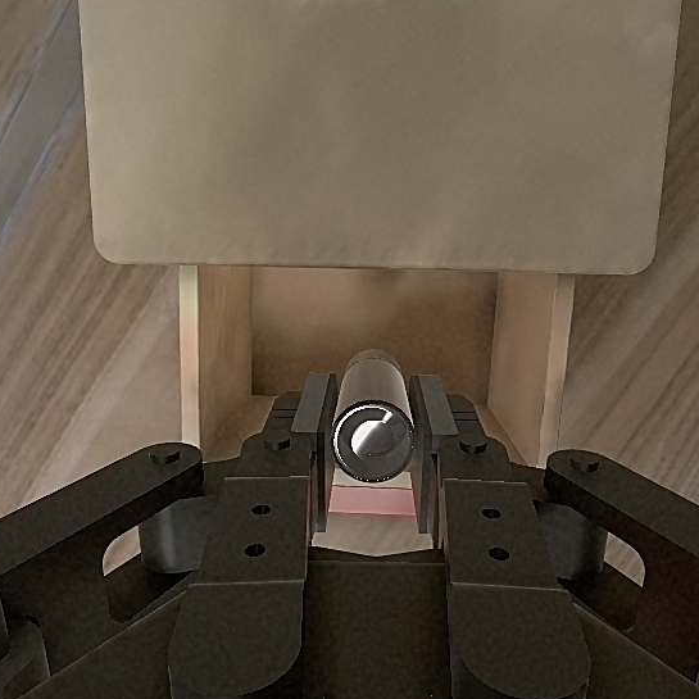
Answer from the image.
Operator: Can you tell me which is farther away, the surface at (380, 63) or the surface at (66, 171)? Answer in a sentence.
Robot: The more distant is the surface at (66, 171).
Operator: How far from the surface at (30, 572) is the surface at (380, 63)? (in metres) Tell me briefly.
Robot: About 0.138 m.
Operator: Please report the distance between the lens and the surface at (30, 572). (in metres) Answer in a sentence.
Robot: Its depth is about 0.084 m.
Operator: Of the surface at (488, 508) and the surface at (141, 237), which lies nearer to the camera? Tell me briefly.
Robot: Closer: the surface at (488, 508)
Operator: Can you tell how far the surface at (589, 482) is from the camera? (in metres) Answer in a sentence.
Robot: The surface at (589, 482) sits about 0.103 m away.
Operator: How far would I have to move to get from the surface at (488, 508) to the surface at (141, 237) in a straight line? (in metres) Tell me briefly.
Robot: Best guess: 0.126 m.
Operator: For this image, determine the depth of the surface at (90, 437). (in metres) Answer in a sentence.
Robot: I'd estimate 0.303 m.
